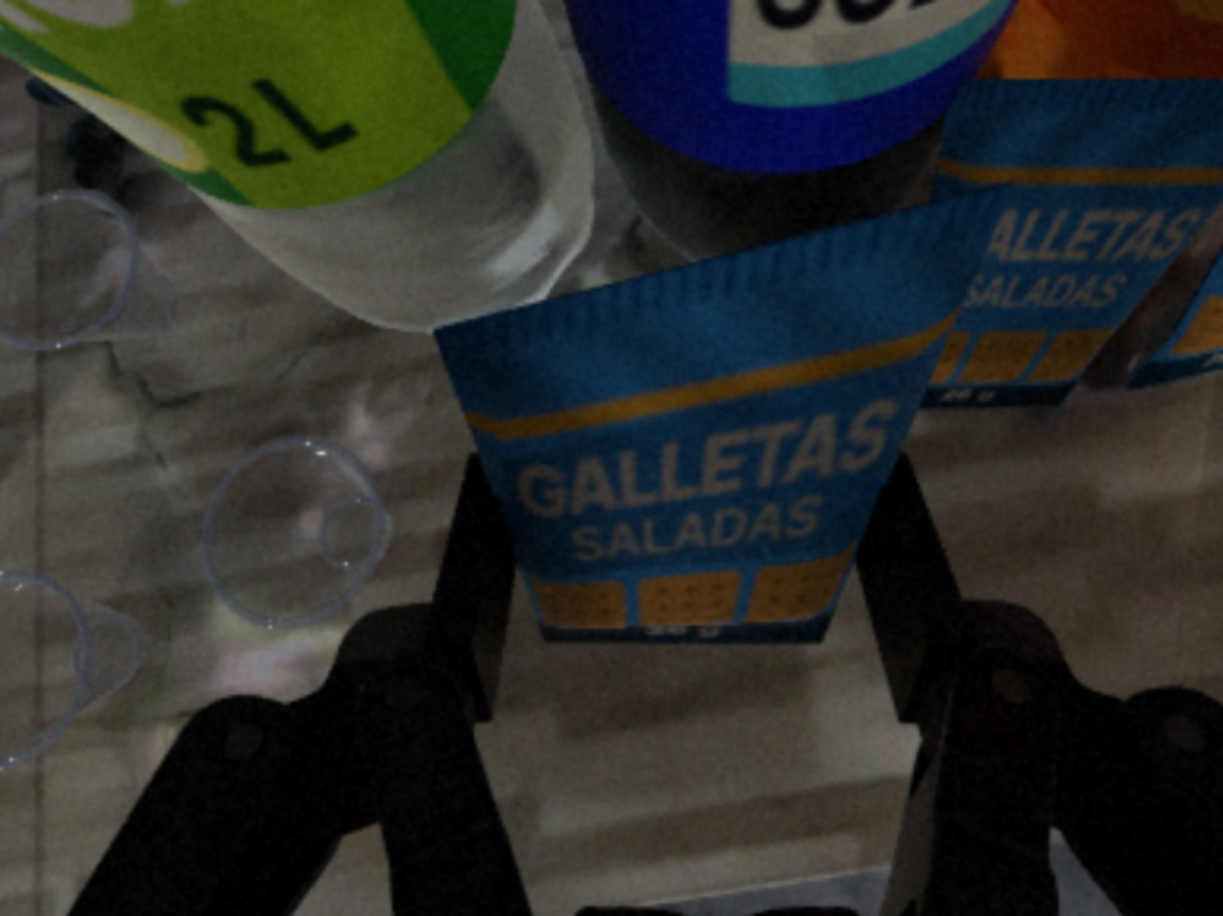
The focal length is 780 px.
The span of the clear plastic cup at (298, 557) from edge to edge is 53 millimeters.
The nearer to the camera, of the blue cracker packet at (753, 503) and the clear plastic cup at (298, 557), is the blue cracker packet.
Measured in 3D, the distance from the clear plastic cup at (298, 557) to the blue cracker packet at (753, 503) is 179 millimeters.
